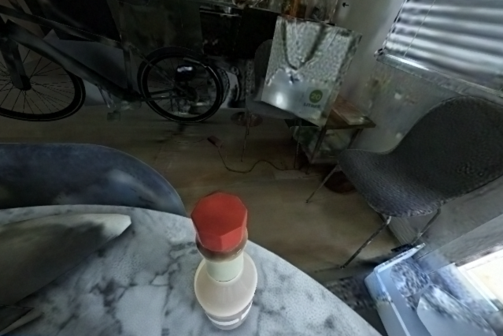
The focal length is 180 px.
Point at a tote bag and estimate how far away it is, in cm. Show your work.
Pixel: (294, 81)
Edge pixels: (270, 51), (343, 81)
Apparent span = sqrt((343 - 270)^2 + (81 - 51)^2) = 79 px
Real span ≈ 47.0 cm
Depth = focal length * real span / apparent span = 180 * 47.0 / 79 = 107.1 cm
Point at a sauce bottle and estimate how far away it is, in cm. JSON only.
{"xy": [218, 296], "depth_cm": 11.7}
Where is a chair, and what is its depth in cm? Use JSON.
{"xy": [429, 170], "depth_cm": 89.8}
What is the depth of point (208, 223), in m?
0.073
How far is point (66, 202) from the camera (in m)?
0.310
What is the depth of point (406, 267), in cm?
94.2
